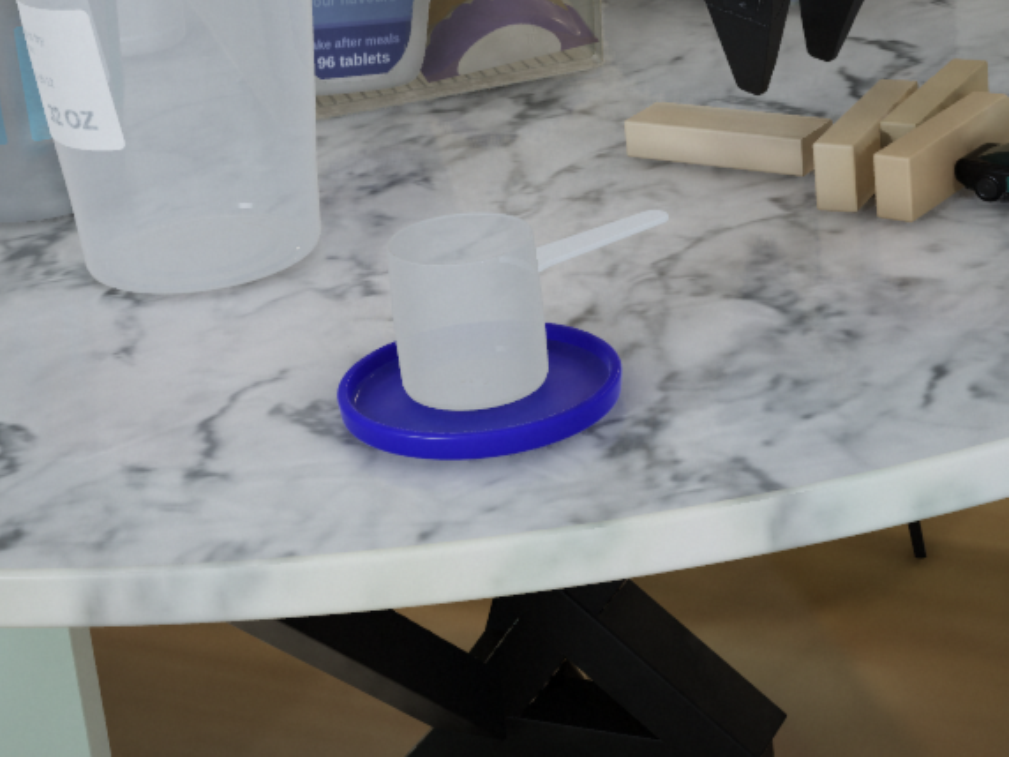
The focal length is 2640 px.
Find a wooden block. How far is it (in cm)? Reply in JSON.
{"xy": [725, 134], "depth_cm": 96.8}
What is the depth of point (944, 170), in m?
0.914
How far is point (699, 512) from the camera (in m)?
0.717
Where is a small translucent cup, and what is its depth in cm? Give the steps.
Position in the image: (477, 336)
Opposite edges: (527, 222), (529, 395)
Size in pixels = sqrt((529 - 527)^2 + (395 - 222)^2) = 173 px
Actual size ≈ 5.2 cm
Distance = focal length * actual size / size in pixels = 2640 * 5.2 / 173 = 79.4 cm
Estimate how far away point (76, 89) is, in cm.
88.7
